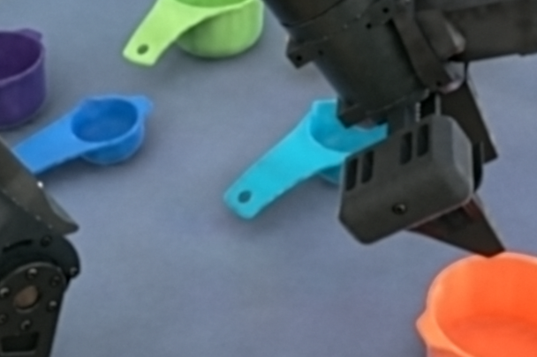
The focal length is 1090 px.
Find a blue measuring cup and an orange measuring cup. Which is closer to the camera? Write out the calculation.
Blue measuring cup: pixel (98, 140), depth ≈ 77.2 cm
Orange measuring cup: pixel (521, 330), depth ≈ 62.0 cm
Depths: 62.0 < 77.2
Closer to the camera: orange measuring cup
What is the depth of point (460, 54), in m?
0.493
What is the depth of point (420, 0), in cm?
49.4
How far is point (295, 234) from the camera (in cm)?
69.4
